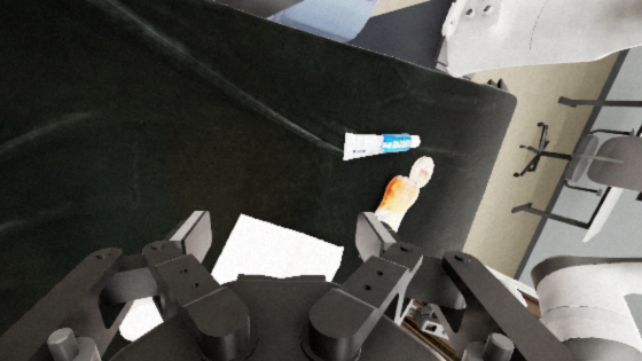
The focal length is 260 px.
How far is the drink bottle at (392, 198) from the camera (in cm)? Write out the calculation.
Real size ~ 5.8 cm
Edges: (384, 193), (407, 208)
Size in the image = sqrt((407 - 384)**2 + (208 - 193)**2) = 27 px
Depth = focal length * real size / size in the image = 260 * 5.8 / 27 = 55.9 cm
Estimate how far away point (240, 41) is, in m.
0.34
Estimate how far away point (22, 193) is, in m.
0.28
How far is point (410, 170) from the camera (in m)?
0.64
